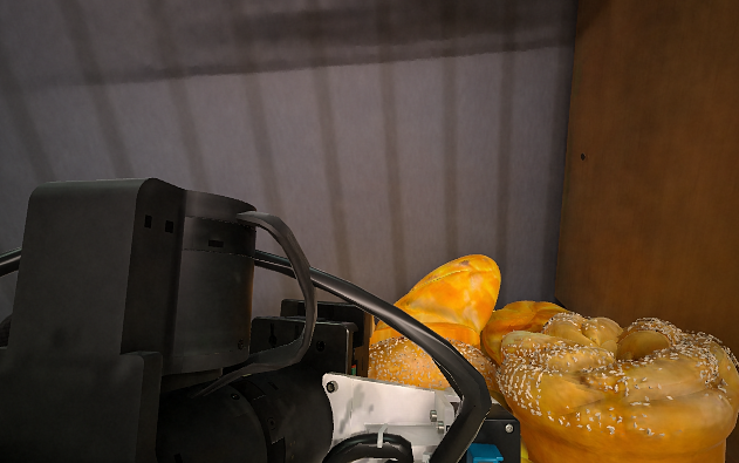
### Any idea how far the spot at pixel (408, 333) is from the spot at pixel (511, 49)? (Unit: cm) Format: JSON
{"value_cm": 31.2}

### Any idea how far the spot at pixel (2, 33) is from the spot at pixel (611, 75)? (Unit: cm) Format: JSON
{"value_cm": 45.2}

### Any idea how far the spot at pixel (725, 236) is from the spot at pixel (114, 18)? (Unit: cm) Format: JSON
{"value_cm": 43.0}

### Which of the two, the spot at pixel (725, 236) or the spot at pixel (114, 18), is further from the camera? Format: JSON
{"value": "spot at pixel (114, 18)"}

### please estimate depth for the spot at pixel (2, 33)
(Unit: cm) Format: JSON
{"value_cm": 28.3}

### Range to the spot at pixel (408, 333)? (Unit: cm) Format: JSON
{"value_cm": 15.1}

